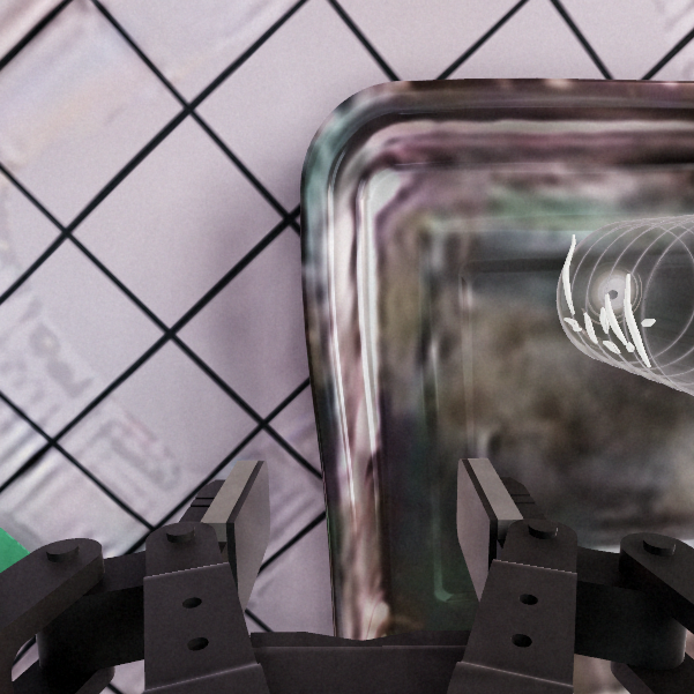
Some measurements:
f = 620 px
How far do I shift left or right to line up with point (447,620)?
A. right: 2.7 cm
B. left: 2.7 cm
A. right: 2.7 cm

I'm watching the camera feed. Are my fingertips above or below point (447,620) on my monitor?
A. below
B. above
B. above

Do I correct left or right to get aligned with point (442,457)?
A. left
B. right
B. right

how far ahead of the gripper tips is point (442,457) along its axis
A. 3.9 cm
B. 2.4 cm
A. 3.9 cm

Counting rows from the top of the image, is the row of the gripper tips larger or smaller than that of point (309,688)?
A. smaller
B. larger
A. smaller

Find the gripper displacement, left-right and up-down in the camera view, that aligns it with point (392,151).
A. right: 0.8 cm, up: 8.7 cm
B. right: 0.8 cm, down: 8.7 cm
A. right: 0.8 cm, up: 8.7 cm

